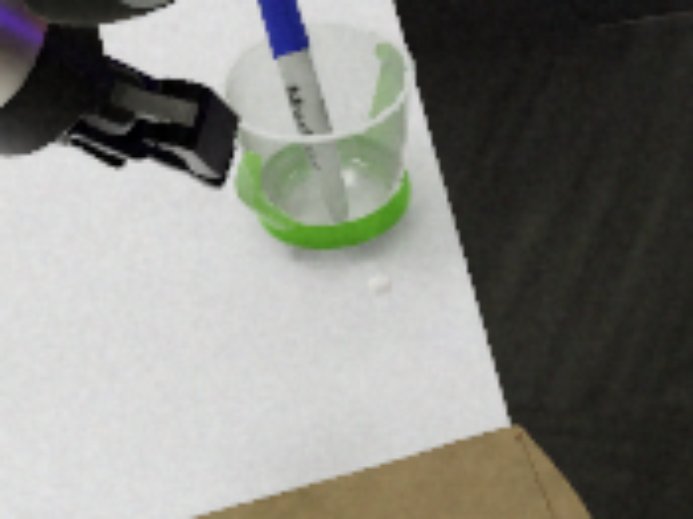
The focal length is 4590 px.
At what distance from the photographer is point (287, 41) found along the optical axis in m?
2.098

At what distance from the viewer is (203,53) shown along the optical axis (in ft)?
7.327

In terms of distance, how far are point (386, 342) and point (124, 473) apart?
0.447 feet

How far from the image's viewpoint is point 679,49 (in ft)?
10.746

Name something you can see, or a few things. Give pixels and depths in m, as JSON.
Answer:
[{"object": "marker", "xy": [302, 65], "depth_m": 2.100}]

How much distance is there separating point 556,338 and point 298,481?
1.074 meters

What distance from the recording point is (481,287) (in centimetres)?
309.5

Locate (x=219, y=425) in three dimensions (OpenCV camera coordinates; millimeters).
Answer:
(-56, 73, 2018)

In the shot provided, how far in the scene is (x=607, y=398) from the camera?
117.84 inches

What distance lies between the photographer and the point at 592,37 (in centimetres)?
329.8

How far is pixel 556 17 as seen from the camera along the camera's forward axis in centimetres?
332.2

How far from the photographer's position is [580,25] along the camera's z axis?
3311mm

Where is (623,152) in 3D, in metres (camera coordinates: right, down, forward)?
(0.192, -0.074, 3.191)
